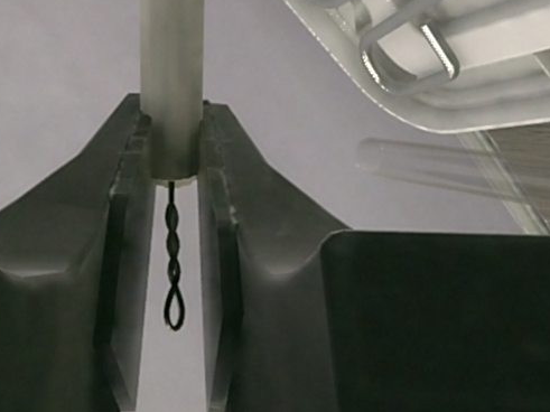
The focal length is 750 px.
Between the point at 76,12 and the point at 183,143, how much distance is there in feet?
0.663

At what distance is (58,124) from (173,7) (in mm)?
203

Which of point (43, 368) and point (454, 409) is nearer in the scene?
point (454, 409)

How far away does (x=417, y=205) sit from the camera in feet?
1.344

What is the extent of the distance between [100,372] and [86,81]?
23.7cm

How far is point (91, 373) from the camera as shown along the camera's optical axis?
85 mm

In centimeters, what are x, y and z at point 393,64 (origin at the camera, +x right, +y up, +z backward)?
(4.6, 5.6, -29.8)

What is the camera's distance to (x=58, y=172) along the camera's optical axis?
10.0 centimetres

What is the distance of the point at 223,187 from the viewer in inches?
3.98

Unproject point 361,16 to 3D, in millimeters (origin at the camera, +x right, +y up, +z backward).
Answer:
(33, 73, -290)

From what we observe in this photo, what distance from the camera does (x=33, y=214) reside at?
86 millimetres

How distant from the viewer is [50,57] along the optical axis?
303mm

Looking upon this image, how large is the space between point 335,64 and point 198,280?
0.414 feet

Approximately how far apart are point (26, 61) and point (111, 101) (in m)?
0.040

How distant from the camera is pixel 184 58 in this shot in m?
0.123

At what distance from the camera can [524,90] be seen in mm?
251

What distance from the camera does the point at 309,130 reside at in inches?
14.59

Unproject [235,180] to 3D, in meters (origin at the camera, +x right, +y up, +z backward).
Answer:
(-0.006, 0.004, -0.103)

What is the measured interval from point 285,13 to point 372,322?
33.4cm
